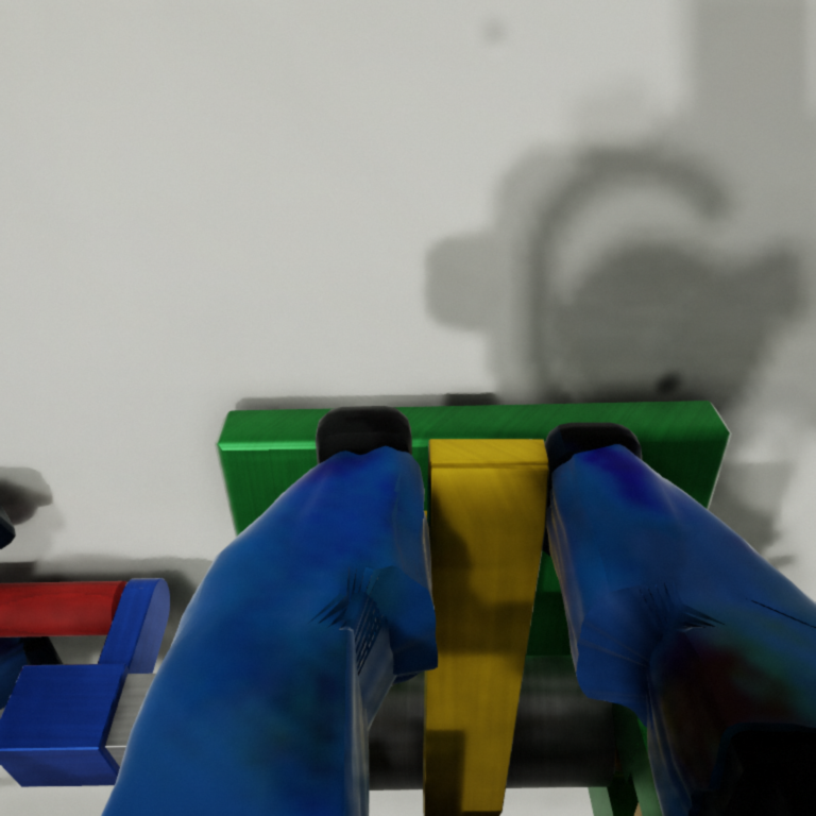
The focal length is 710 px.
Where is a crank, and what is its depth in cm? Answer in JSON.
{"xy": [62, 743], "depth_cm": 13.0}
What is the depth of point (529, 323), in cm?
13.1
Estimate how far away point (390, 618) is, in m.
0.061
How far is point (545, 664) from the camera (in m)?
0.138
